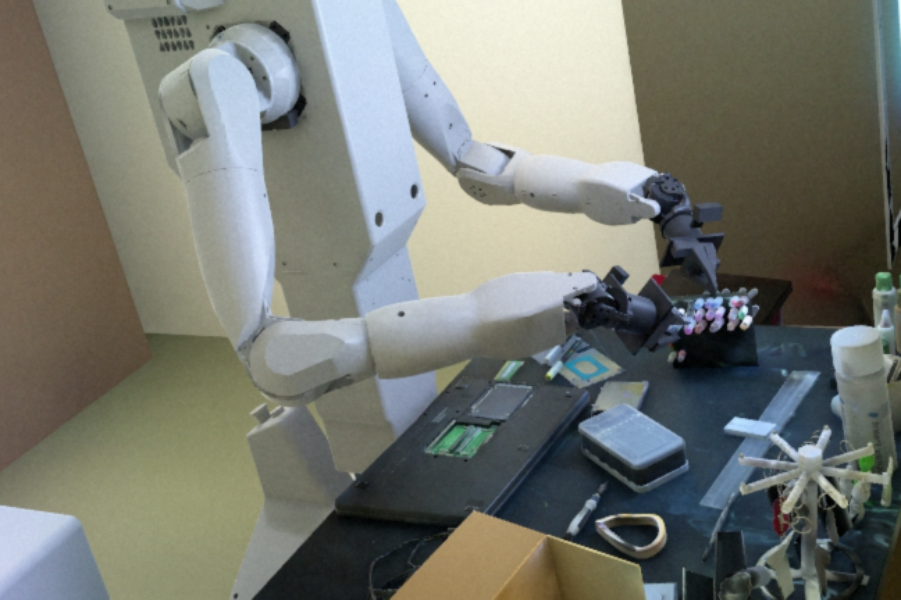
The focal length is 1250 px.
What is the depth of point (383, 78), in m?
2.018
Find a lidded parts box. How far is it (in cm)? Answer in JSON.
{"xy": [644, 470], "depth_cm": 178.0}
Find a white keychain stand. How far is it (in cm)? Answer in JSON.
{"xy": [815, 553], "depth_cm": 148.6}
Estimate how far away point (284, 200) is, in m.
2.047
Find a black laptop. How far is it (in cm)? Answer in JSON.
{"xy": [451, 467], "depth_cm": 190.7}
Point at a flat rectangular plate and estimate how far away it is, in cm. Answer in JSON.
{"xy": [595, 370], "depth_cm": 215.0}
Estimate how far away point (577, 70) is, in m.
3.422
